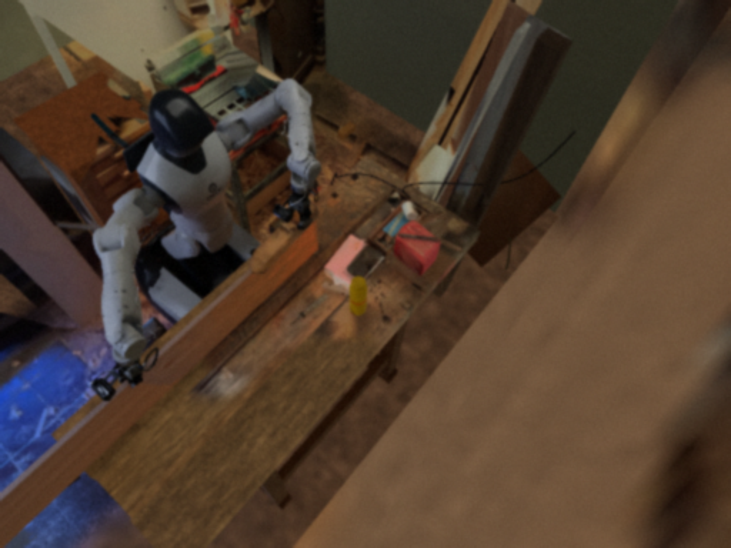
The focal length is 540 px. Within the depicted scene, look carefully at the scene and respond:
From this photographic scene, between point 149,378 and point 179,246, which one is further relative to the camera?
point 179,246

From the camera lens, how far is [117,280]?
1.59m

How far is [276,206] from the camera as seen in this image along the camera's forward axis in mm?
1864

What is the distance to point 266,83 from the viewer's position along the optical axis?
2803 mm

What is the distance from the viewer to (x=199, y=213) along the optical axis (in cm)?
210.5

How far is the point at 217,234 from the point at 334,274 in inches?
21.06

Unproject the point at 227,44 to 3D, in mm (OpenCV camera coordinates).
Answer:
(-731, -1216, 2880)

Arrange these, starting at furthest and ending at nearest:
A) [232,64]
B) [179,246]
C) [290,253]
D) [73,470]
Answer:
[232,64] > [179,246] > [290,253] > [73,470]

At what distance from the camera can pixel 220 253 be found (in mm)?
2999

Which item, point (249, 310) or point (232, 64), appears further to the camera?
point (232, 64)

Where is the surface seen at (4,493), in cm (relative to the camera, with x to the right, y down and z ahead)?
(-103.6, 63.0, 155.9)

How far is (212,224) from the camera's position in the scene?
2262mm

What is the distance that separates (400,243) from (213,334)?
2.655ft

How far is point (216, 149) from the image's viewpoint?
1983mm

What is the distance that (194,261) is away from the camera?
2.80m

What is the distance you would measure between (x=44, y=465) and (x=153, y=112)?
1115 millimetres

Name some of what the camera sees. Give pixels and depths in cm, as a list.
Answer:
- wooden plank (120, 411): 179.3 cm
- dark rounded slab (363, 263): 230.4 cm
- yellow bottle (356, 301): 207.3 cm
- long wooden block (276, 244): 196.0 cm
- wooden tray (386, 241): 237.9 cm

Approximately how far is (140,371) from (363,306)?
0.83 metres
